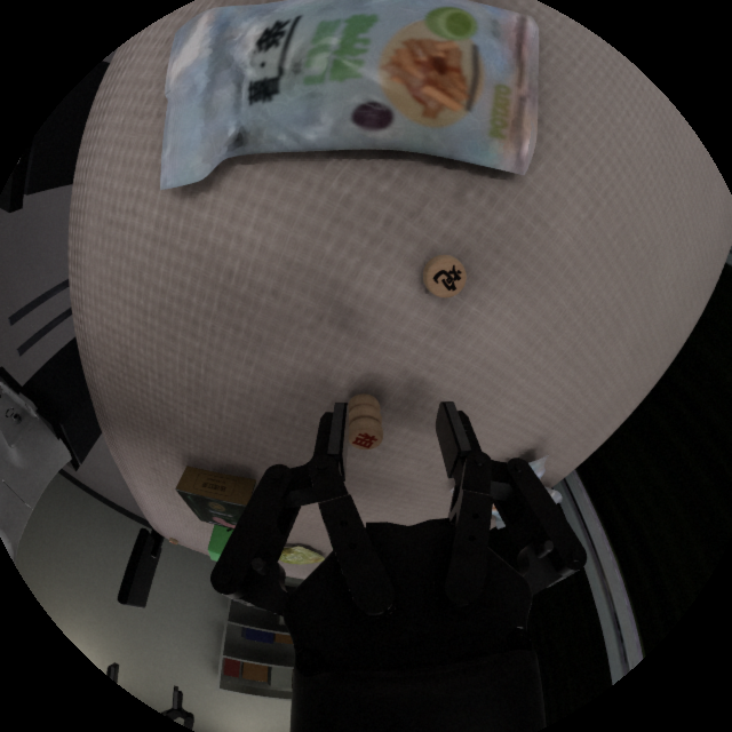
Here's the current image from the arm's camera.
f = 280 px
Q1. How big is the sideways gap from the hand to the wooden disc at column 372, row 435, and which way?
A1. Left 1.1 cm

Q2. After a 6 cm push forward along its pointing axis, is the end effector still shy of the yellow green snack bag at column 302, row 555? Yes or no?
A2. No

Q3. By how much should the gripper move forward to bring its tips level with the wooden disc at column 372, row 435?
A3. 1.6 cm

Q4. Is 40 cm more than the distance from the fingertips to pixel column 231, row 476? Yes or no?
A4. Yes

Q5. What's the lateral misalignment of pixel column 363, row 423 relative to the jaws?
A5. Left 1.7 cm

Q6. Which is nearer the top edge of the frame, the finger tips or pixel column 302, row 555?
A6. The finger tips

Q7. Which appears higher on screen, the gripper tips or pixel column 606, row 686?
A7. The gripper tips

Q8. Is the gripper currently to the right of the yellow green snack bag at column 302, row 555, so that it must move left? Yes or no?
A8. Yes

